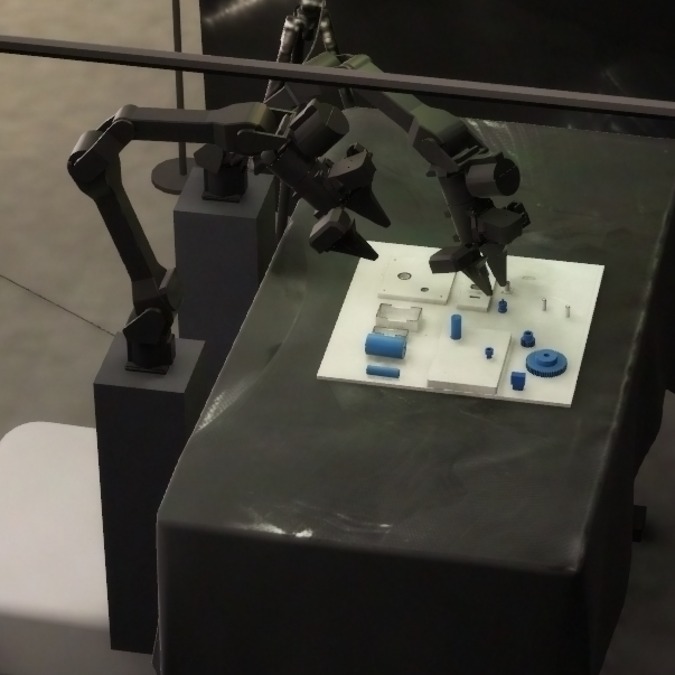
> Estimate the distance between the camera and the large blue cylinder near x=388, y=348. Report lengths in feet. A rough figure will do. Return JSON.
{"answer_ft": 14}
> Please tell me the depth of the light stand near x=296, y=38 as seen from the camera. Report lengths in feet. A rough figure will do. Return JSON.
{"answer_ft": 17}
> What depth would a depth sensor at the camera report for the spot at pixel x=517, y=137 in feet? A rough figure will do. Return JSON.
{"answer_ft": 16}
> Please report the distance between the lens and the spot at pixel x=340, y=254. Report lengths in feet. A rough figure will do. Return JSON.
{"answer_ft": 15}
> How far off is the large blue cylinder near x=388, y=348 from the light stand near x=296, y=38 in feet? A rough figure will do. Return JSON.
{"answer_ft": 3}
